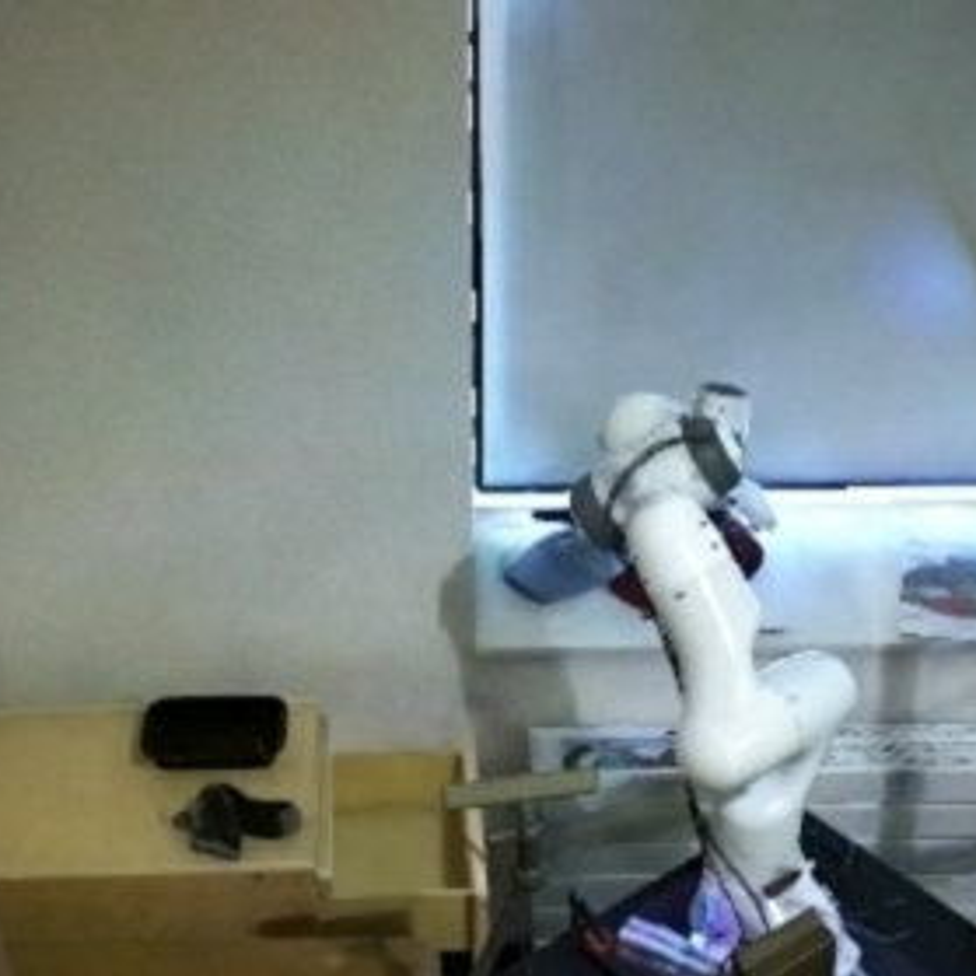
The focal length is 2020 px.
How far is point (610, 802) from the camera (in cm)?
324.2
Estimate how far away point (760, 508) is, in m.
2.984
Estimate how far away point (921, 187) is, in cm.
311.8
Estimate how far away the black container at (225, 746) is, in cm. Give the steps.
Actual size ≈ 22.7 cm
Edges: (139, 732), (285, 732)
Size in the image = 285 − 139 = 146 px
Depth = focal length × actual size ÷ size in the image = 2020 × 22.7 ÷ 146 = 314.1 cm
